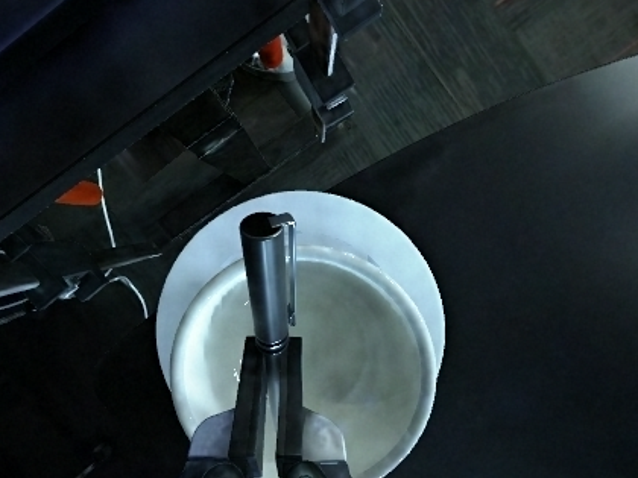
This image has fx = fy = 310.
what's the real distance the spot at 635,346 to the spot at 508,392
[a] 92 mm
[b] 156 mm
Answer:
[a] 92 mm
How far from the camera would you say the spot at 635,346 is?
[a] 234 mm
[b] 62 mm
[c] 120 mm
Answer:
[a] 234 mm
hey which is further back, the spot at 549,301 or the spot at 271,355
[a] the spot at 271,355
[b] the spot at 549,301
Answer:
[b] the spot at 549,301
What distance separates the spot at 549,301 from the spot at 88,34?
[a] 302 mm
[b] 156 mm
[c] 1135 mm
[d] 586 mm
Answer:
[a] 302 mm
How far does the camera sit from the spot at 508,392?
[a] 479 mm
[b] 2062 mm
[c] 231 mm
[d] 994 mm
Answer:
[c] 231 mm
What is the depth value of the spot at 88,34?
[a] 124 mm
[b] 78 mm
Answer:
[a] 124 mm
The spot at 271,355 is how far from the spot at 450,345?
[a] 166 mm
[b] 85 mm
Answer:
[a] 166 mm
